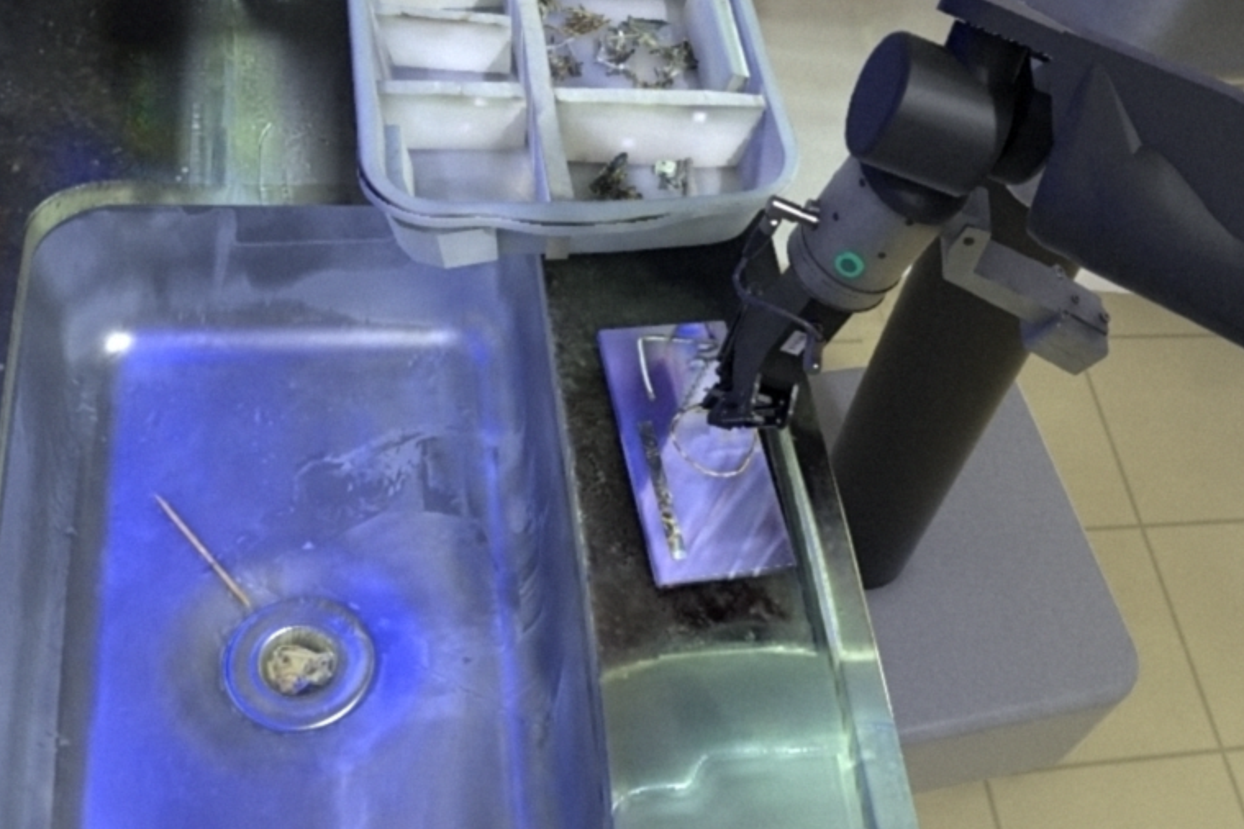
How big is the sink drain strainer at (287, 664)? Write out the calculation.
Real span ~ 8.9 cm
Opposite edges: (221, 664), (373, 664)
Apparent span = 373 - 221 = 152 px
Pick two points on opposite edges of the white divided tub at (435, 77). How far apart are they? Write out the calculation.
Real span ~ 27.0 cm
Opposite edges: (351, 52), (758, 22)
Apparent span = sqrt((758 - 351)**2 + (52 - 22)**2) = 408 px
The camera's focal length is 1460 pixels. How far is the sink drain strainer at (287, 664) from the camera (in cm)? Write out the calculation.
Distance from the camera = focal length * real span / apparent span = 1460 * 8.9 / 152 = 85.5 cm
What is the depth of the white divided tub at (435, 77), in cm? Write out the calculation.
Distance from the camera = focal length * real span / apparent span = 1460 * 27.0 / 408 = 96.6 cm
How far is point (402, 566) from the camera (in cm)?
94.4
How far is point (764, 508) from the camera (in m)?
0.84
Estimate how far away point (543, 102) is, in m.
0.92
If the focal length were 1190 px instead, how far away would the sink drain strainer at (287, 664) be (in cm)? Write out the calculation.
Distance from the camera = focal length * real span / apparent span = 1190 * 8.9 / 152 = 69.7 cm
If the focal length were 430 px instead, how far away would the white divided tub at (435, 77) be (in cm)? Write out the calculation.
Distance from the camera = focal length * real span / apparent span = 430 * 27.0 / 408 = 28.5 cm
